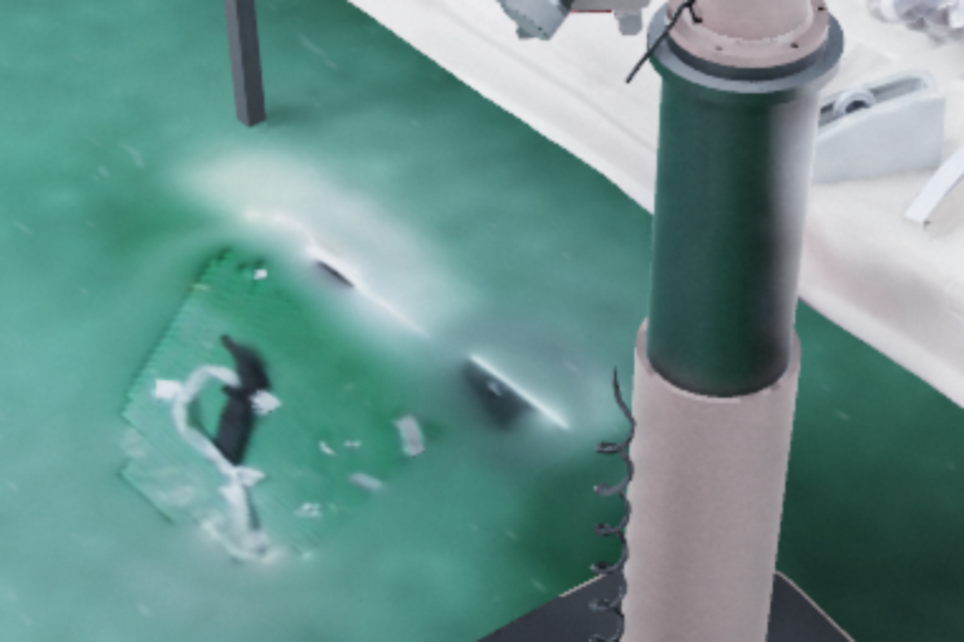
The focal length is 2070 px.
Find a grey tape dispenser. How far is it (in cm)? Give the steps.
Position in the image: (884, 139)
Endpoints: (869, 83), (884, 175)
Apparent size = sqrt((884 - 869)^2 + (175 - 83)^2) = 93 px
Actual size: about 10.3 cm
Distance = focal length * actual size / apparent size = 2070 * 10.3 / 93 = 229.3 cm
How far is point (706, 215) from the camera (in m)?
1.795
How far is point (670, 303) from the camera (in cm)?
188.7
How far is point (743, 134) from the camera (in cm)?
172.9
